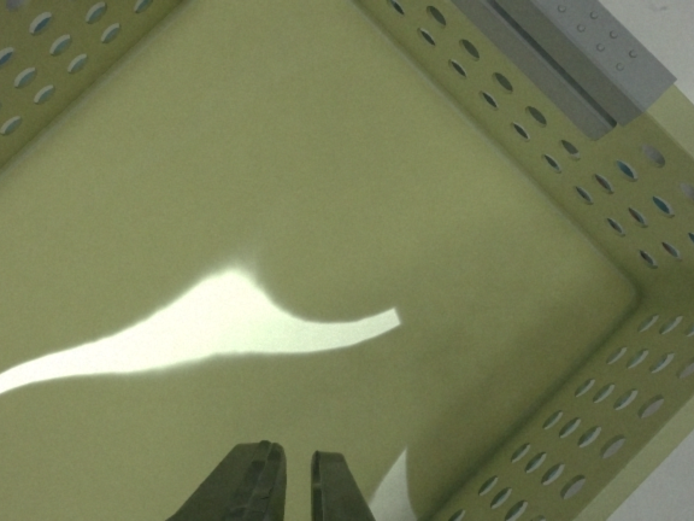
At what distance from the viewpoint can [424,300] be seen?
0.923 ft

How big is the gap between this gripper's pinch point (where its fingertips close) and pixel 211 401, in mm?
139

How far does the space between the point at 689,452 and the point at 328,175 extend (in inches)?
8.70

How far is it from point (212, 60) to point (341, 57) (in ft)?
0.15

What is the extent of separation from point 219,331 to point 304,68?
0.322ft

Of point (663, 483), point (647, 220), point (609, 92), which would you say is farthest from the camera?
point (663, 483)

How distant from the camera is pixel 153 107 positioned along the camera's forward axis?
283 millimetres

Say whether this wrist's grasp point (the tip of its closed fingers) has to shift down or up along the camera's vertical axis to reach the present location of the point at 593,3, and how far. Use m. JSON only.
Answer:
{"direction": "up", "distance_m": 0.097}

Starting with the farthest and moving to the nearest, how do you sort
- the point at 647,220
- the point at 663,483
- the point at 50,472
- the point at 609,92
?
the point at 663,483
the point at 50,472
the point at 647,220
the point at 609,92

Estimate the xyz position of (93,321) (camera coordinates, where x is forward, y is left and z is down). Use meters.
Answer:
(0.276, 0.088, 0.021)

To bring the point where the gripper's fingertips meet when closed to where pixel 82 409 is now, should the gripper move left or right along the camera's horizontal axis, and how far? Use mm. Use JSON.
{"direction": "left", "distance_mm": 82}

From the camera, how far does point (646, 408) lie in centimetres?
21.7

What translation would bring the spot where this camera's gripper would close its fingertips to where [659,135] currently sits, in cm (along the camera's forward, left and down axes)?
(6.5, -9.0, -6.4)

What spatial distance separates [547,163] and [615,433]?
96 millimetres

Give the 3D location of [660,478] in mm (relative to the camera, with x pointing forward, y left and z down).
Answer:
(368, -145, 100)

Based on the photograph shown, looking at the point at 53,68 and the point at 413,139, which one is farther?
the point at 413,139

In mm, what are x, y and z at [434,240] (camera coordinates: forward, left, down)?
(283, -31, -7)

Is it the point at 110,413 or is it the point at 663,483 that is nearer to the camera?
the point at 110,413

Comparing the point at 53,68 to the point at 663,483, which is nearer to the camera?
the point at 53,68

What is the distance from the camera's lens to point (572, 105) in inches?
9.07

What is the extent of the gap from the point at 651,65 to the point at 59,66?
7.02 inches

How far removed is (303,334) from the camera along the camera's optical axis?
0.28 metres

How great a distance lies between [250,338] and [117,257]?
5.4cm

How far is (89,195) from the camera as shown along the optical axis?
28.0 centimetres

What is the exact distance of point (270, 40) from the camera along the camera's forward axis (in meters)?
0.29

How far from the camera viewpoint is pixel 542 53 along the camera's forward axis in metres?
0.23

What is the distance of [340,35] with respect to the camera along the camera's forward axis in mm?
288
